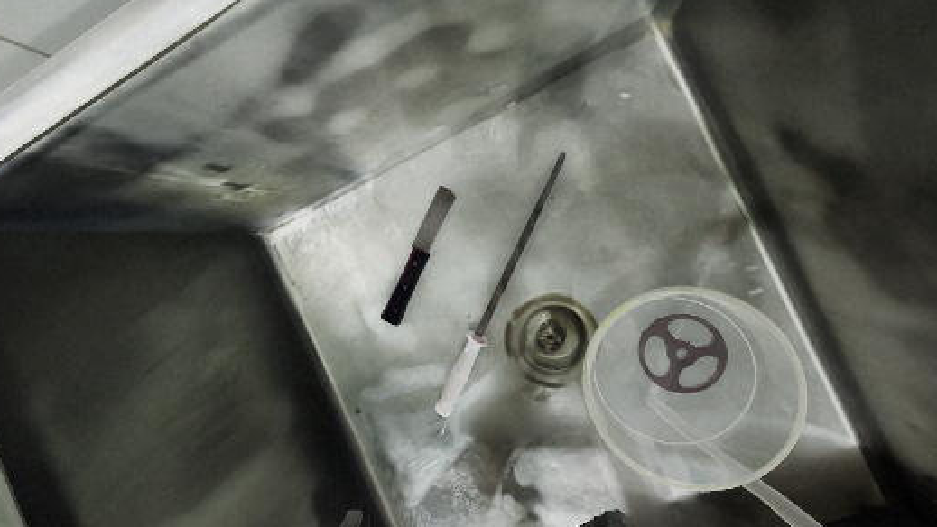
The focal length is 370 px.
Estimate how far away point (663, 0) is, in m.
0.412
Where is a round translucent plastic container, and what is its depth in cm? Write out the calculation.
Location: (732, 417)
Edge pixels: (695, 286), (695, 490)
Apparent size = 490 - 286 = 204 px
Real size: about 22.5 cm
Depth = focal length * real size / apparent size = 370 * 22.5 / 204 = 40.8 cm
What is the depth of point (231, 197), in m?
0.395
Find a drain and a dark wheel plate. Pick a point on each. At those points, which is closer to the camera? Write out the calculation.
Drain: pixel (553, 349), depth: about 52.7 cm
Dark wheel plate: pixel (665, 379), depth: about 45.4 cm
Compare the depths: 45.4 < 52.7
Closer: dark wheel plate
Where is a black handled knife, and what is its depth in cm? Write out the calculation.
Location: (417, 266)
Edge pixels: (389, 322), (448, 189)
Apparent size = sqrt((448 - 389)^2 + (322 - 189)^2) = 145 px
Real size: about 19.8 cm
Depth = focal length * real size / apparent size = 370 * 19.8 / 145 = 50.5 cm
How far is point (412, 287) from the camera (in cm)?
49.8
